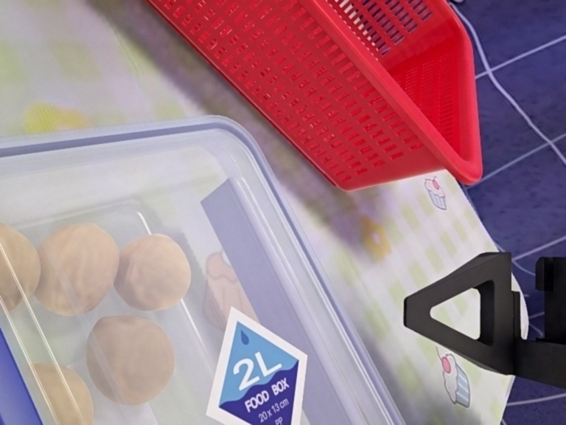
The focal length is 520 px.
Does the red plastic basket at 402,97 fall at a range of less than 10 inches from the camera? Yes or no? No.
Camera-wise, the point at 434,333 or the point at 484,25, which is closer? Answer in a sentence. It looks like the point at 434,333 is nearer.
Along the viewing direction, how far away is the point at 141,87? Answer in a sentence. The depth is 12.6 inches.
